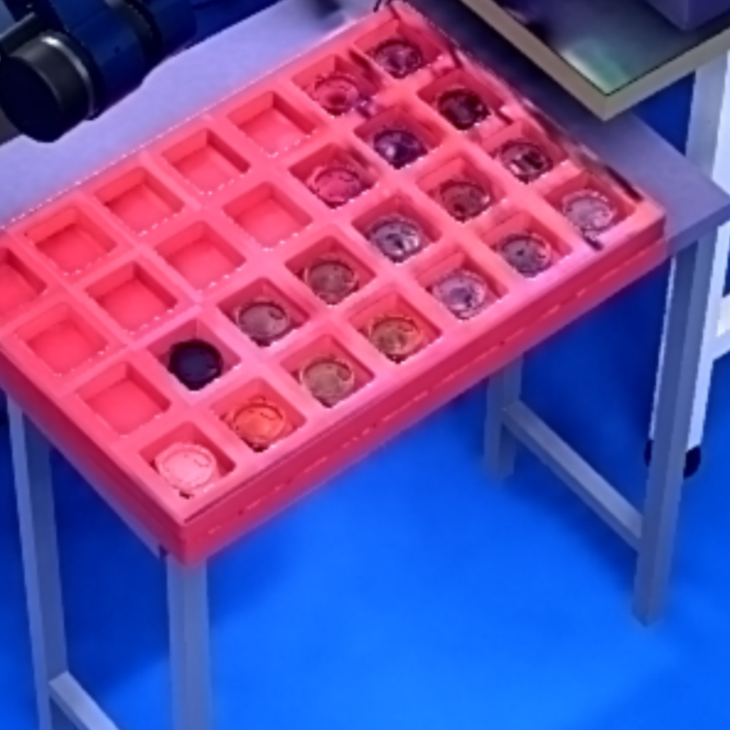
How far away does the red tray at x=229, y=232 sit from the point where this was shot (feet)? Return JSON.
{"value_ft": 9.2}
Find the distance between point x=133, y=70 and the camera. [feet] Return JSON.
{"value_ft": 8.1}
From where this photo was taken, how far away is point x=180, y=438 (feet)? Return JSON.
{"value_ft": 8.8}
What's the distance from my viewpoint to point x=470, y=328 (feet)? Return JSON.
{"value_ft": 9.0}
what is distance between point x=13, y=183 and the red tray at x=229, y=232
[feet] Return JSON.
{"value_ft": 0.8}
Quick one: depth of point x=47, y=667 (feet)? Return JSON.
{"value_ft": 10.3}
